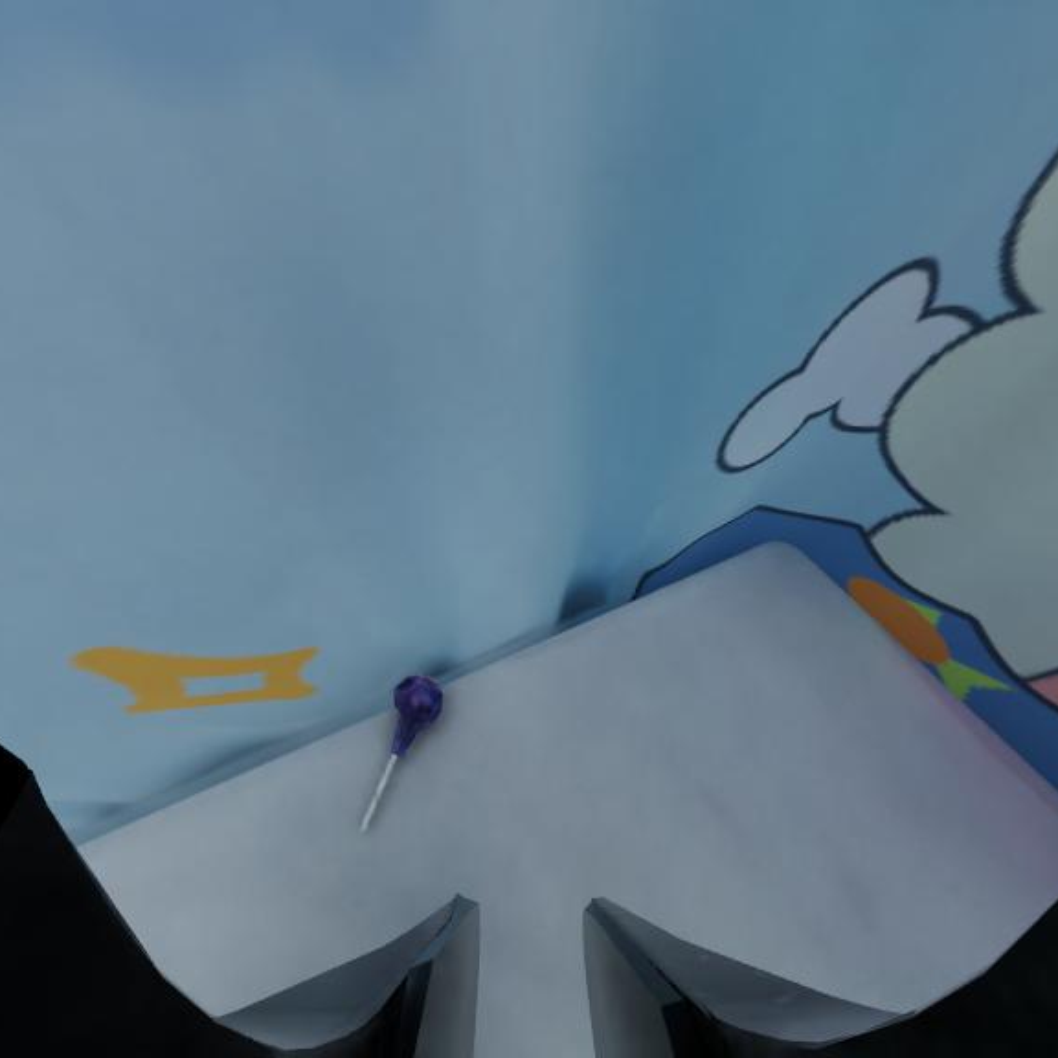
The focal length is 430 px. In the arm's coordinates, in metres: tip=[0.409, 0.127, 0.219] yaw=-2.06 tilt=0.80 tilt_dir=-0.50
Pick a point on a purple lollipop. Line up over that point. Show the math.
Purple lollipop: pixel (423, 706)
Spot straight below the gripper: (519, 877)
Gap right in the image ≈ -0.052 m
Gap up in the image ≈ 0.073 m
Image right, in the arm's axes = (cos(yaw), sin(yaw)) = (cos(-2.06), sin(-2.06)) = (-0.470, -0.883)
Image up, in the arm's axes = (-sin(yaw), cos(yaw)) = (0.883, -0.470)
Move = gap right × image right + gap up × image up = -0.052 × (-0.470, -0.883) + 0.073 × (0.883, -0.470) = (0.089, 0.012) m
Target = tip + move = (0.409, 0.127) + (0.089, 0.012) = (0.498, 0.139) m
Length of the move = √(0.089² + 0.012²) = 0.090 m
Lined up before the move (within 0.02 m)? 0.090 ≥ 0.02, so no
